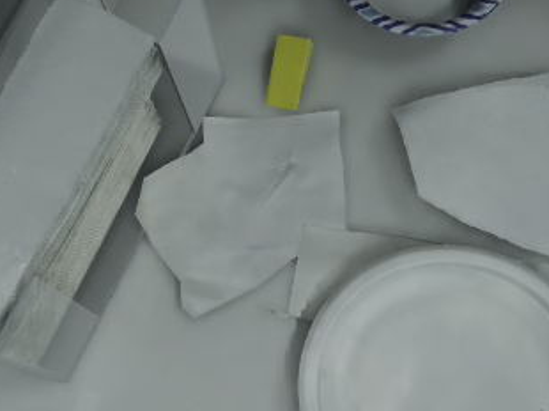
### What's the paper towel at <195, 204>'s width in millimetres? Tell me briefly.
Best guess: 181 mm.

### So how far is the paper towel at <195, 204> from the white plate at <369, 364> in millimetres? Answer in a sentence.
The distance is about 196 mm.

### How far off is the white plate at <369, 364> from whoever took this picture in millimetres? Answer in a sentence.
I'd say 608 mm.

